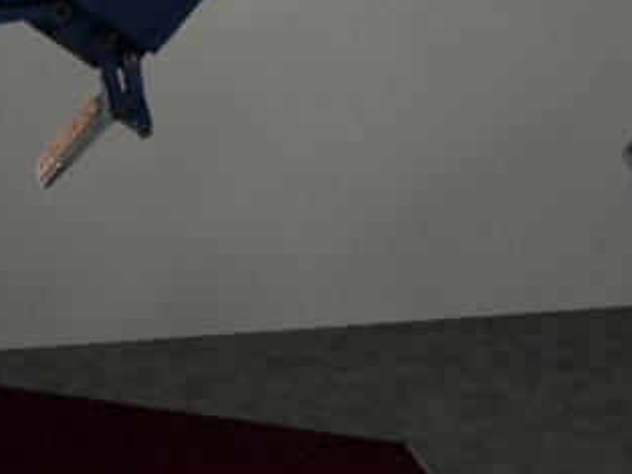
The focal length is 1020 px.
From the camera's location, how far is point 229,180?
2483mm

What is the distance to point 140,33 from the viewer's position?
1.691ft

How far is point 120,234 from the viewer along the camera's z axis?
2.469 metres

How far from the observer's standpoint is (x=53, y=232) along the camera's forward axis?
2.420m

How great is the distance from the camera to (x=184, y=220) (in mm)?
2498

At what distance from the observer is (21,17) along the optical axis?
0.496m

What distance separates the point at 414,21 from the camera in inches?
95.78

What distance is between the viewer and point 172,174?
7.995 feet

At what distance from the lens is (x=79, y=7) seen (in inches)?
19.94
